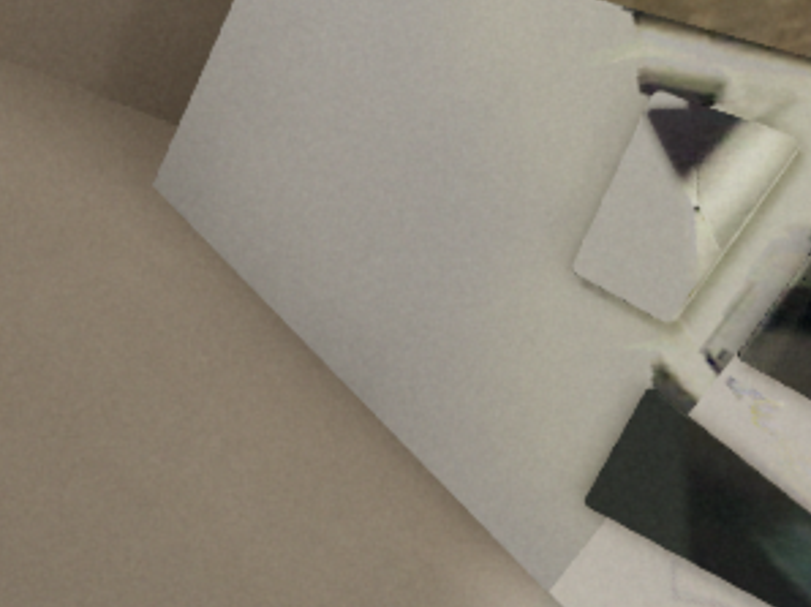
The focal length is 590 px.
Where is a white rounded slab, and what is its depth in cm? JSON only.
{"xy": [676, 181], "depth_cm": 63.1}
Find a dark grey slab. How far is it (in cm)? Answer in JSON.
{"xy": [763, 545], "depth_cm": 55.0}
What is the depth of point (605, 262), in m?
0.67
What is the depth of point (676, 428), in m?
0.61
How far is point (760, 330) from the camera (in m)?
0.57
